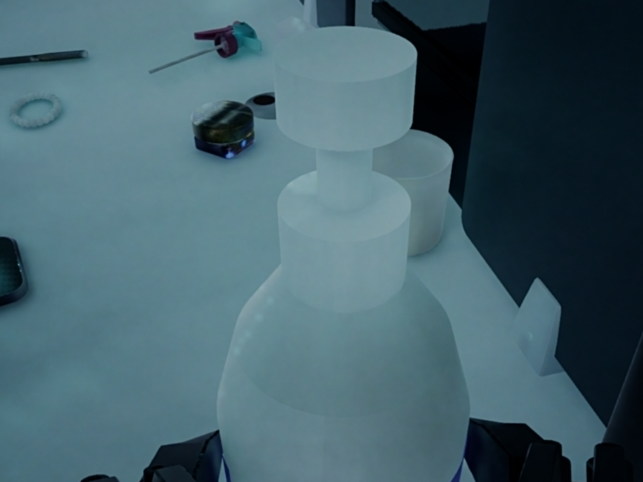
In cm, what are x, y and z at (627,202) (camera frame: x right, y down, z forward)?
(15.7, -2.0, 35.2)

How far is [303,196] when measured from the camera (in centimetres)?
15.7

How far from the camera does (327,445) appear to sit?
0.526 ft

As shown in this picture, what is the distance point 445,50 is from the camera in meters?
1.638

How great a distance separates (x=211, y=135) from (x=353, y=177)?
1.800ft

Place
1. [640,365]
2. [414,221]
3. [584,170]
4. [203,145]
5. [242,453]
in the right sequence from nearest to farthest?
[242,453] < [640,365] < [584,170] < [414,221] < [203,145]

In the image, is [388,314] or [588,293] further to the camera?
[588,293]

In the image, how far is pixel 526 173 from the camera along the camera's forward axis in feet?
1.468

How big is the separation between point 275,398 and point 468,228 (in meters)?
0.414

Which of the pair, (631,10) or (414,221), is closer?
(631,10)

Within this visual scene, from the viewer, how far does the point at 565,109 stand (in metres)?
0.393

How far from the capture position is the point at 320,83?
124 millimetres

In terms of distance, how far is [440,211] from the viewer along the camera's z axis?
55.2 cm

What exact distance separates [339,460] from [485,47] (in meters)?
0.379

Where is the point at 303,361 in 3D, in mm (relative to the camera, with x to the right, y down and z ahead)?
(-4, 28, 158)

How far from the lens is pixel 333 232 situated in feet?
0.478

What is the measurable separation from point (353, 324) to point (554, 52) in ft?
0.977
